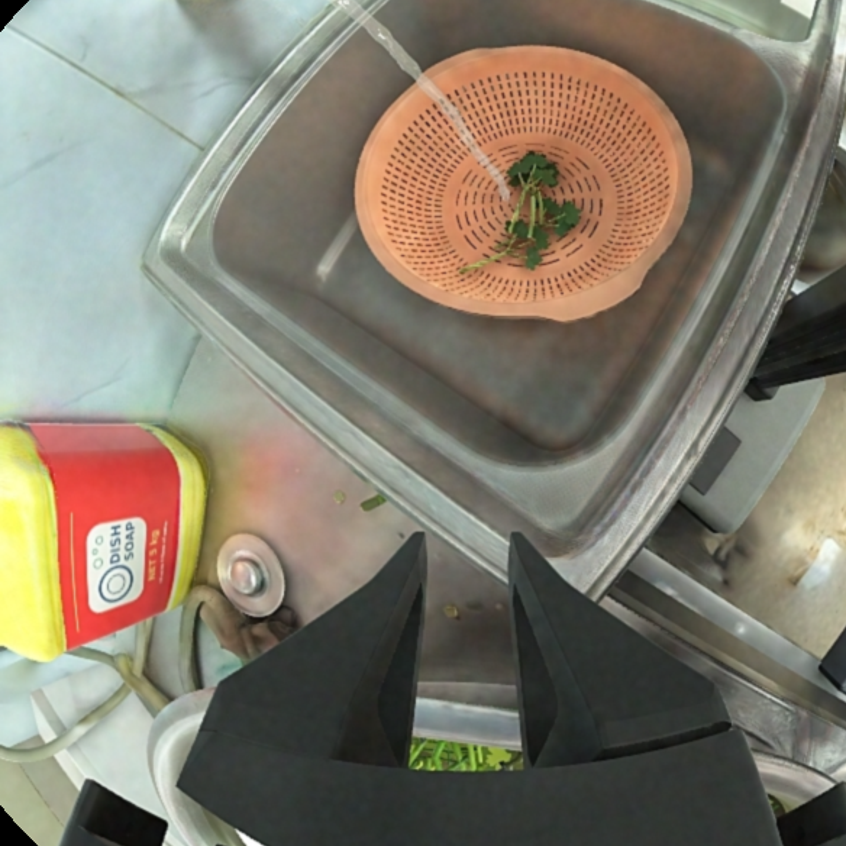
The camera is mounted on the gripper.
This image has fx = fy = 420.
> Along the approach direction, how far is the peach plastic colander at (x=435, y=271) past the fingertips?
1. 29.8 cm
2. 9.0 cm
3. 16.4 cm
1
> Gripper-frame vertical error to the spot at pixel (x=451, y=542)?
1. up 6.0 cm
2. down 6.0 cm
2
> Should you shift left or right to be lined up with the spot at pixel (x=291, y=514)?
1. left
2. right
1
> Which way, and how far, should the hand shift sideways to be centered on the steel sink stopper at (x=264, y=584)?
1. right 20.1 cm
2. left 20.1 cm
2
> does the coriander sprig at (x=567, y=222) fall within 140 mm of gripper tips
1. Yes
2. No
2
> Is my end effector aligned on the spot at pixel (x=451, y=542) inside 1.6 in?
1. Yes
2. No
2
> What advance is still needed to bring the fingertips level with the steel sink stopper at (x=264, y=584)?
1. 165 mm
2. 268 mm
1
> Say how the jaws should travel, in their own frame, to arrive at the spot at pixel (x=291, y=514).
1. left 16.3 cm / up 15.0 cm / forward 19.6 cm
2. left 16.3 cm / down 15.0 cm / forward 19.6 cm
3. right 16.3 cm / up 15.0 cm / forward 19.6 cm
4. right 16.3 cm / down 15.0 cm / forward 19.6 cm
2
